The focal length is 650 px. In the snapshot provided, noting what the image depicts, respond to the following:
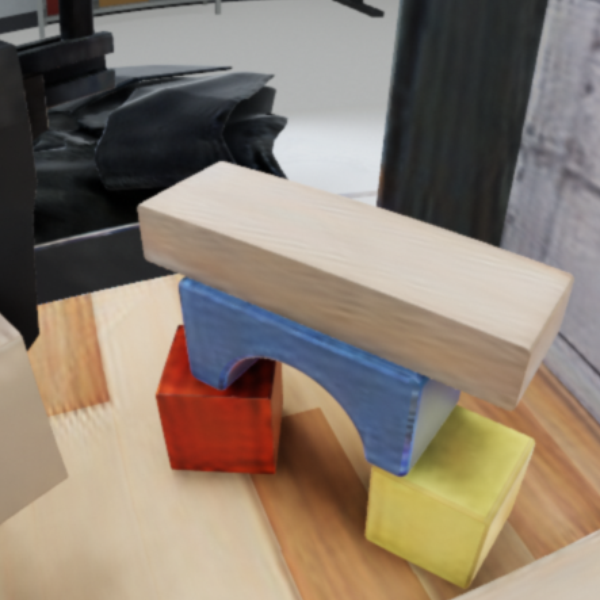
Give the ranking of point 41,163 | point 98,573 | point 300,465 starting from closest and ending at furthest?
point 98,573
point 300,465
point 41,163

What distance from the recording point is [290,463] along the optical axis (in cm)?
17.6

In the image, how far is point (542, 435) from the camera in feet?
0.60

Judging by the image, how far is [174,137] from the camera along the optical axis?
0.36 m

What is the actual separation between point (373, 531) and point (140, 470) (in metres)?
0.07

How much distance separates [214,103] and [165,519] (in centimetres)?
29.4

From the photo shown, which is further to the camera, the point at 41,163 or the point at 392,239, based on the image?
the point at 41,163

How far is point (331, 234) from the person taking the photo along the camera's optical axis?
0.426ft

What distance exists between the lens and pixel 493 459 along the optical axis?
0.453 feet

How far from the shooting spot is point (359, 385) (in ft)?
0.41

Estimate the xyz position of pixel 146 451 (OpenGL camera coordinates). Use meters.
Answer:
(-0.045, -0.042, -0.180)

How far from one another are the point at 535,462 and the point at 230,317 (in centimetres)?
9.9

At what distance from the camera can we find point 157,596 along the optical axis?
14.2 cm

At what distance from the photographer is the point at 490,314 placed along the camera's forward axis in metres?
0.11

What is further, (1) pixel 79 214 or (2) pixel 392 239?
(1) pixel 79 214

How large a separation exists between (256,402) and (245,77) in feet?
1.26

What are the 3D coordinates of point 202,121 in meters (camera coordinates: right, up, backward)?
(-0.059, 0.107, -0.377)
